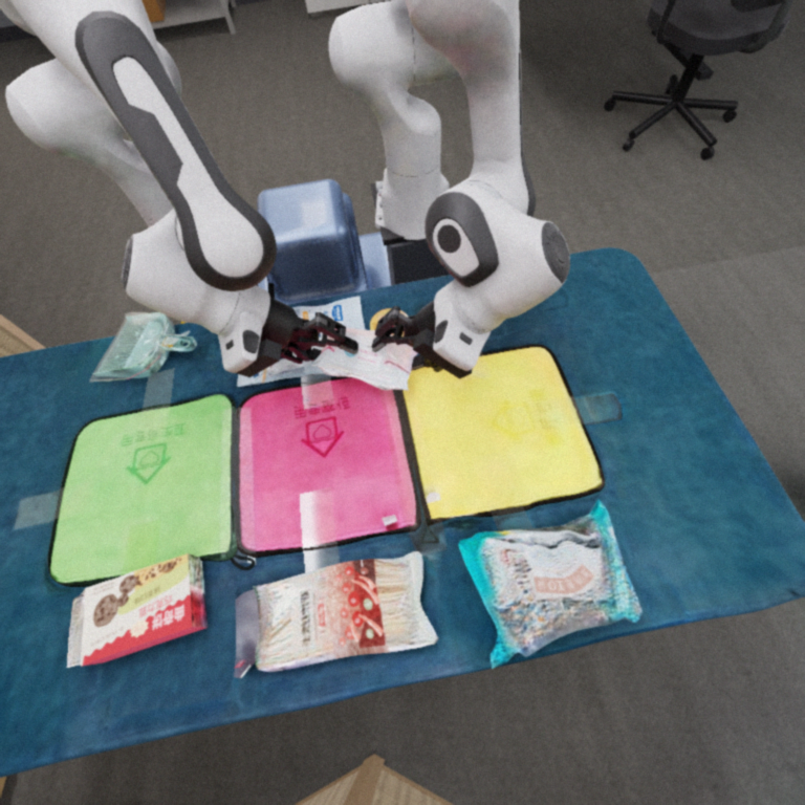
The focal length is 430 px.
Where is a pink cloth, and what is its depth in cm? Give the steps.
Pixel: (339, 471)
Endpoints: (220, 502), (389, 447)
Size in the image = √((389 - 220)² + (502 - 447)²) = 178 px
Physical size ≈ 28.9 cm
Depth = focal length · physical size / size in the image = 430 · 28.9 / 178 = 69.8 cm
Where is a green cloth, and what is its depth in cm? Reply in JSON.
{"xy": [113, 519], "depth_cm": 70.2}
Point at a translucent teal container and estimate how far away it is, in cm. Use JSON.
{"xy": [146, 351], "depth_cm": 80.2}
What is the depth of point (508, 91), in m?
0.494
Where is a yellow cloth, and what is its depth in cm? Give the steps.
Pixel: (513, 417)
Endpoints: (393, 467), (621, 412)
Size in the image = √((621 - 393)² + (467 - 412)²) = 235 px
Physical size ≈ 40.2 cm
Depth = focal length · physical size / size in the image = 430 · 40.2 / 235 = 73.6 cm
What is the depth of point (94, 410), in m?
0.808
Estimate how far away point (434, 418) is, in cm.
75.2
